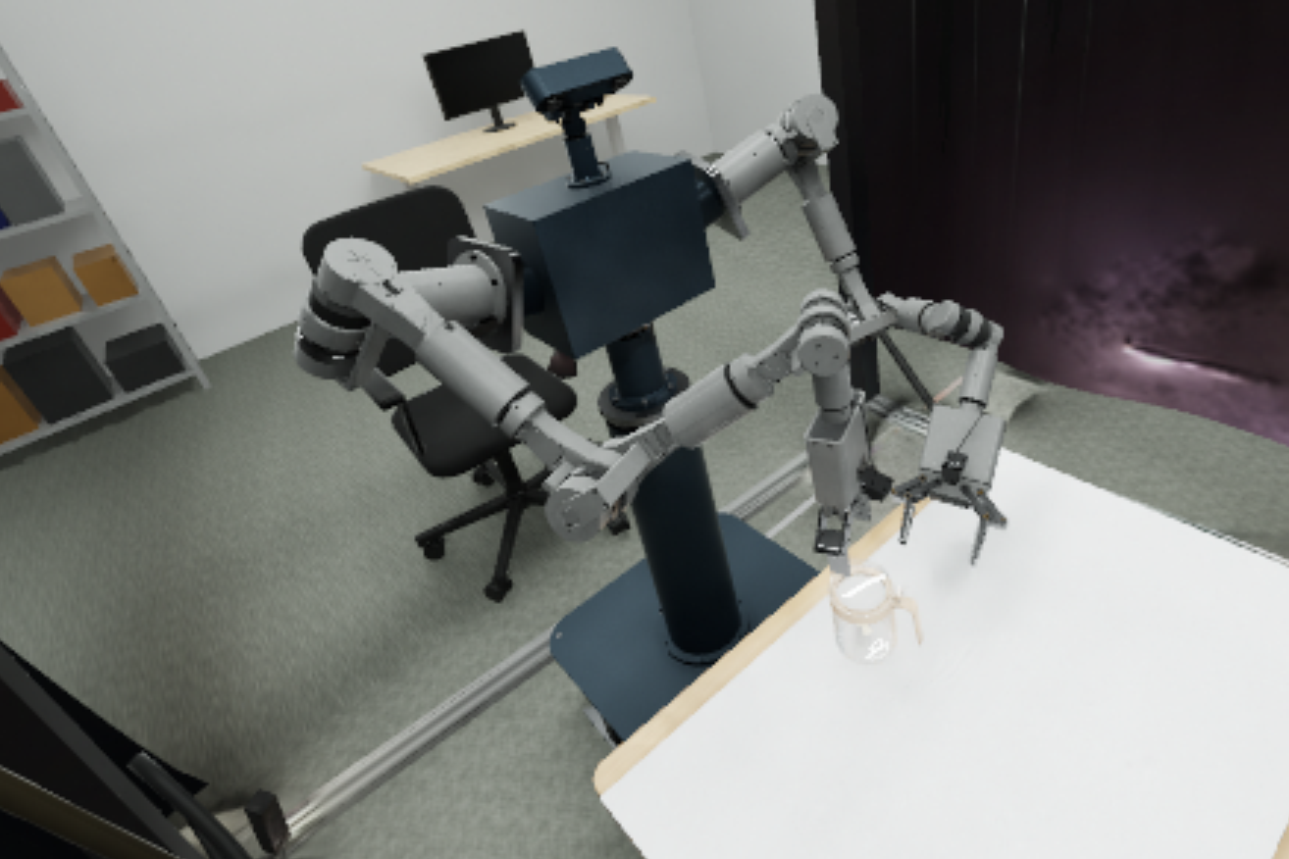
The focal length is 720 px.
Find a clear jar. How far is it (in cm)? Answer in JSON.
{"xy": [851, 598], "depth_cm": 86.2}
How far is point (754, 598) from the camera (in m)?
1.553
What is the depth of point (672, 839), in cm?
76.7
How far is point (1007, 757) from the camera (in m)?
0.782
